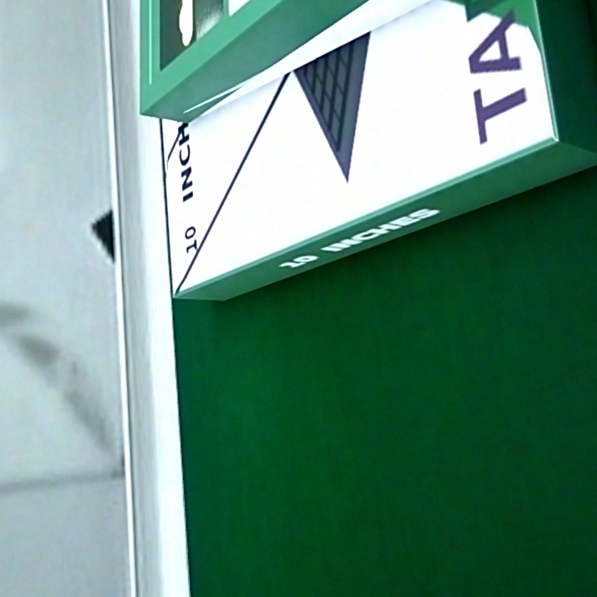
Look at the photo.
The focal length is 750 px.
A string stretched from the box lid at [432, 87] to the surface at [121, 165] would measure 322 mm.
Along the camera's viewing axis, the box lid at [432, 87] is 302 mm out.
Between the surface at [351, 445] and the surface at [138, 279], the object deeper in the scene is the surface at [138, 279].
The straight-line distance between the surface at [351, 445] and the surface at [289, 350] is 72 mm.
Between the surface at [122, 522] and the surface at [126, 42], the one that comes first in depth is the surface at [122, 522].
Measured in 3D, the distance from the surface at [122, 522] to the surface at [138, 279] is 171 mm.
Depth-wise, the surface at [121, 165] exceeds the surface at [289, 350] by 135 mm.
